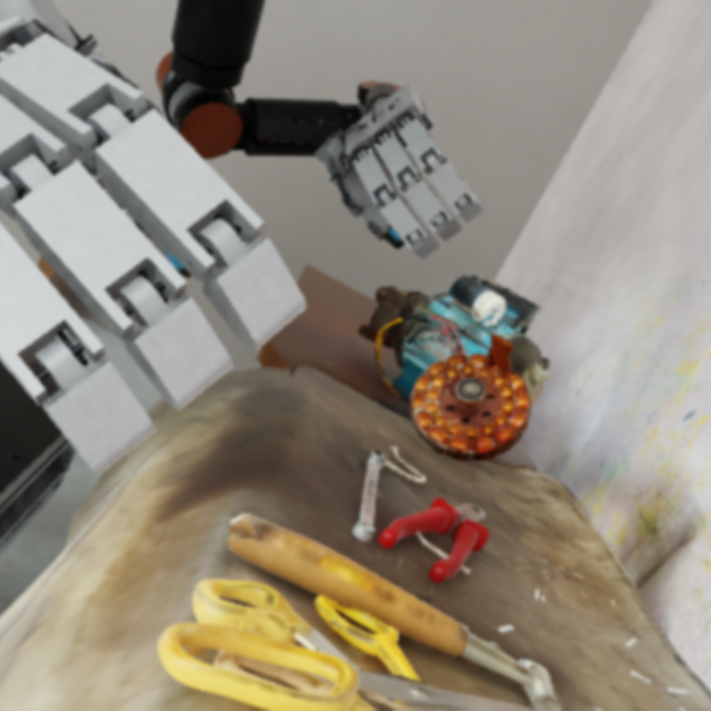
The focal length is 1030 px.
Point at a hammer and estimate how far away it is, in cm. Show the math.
Pixel: (257, 542)
Endpoints: (231, 525), (552, 690)
Size in pixels = sqrt((552 - 231)**2 + (690 - 525)**2) = 361 px
True size ~ 22.8 cm
Depth = focal length * true size / size in pixels = 1030 * 22.8 / 361 = 65.1 cm
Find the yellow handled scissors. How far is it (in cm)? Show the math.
Pixel: (382, 644)
Endpoints: (318, 597), (408, 662)
Size in pixels = sqrt((408 - 318)**2 + (662 - 597)**2) = 111 px
True size ~ 6.6 cm
Depth = focal length * true size / size in pixels = 1030 * 6.6 / 111 = 61.2 cm
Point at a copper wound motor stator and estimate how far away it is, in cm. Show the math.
Pixel: (437, 403)
Endpoints: (410, 407), (531, 407)
Size in pixels = 531 - 410 = 121 px
True size ~ 12.9 cm
Depth = focal length * true size / size in pixels = 1030 * 12.9 / 121 = 109.8 cm
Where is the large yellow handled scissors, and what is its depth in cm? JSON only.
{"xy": [279, 636], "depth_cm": 54.1}
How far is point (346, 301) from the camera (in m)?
1.778
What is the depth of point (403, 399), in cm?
128.8
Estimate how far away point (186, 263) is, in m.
0.350
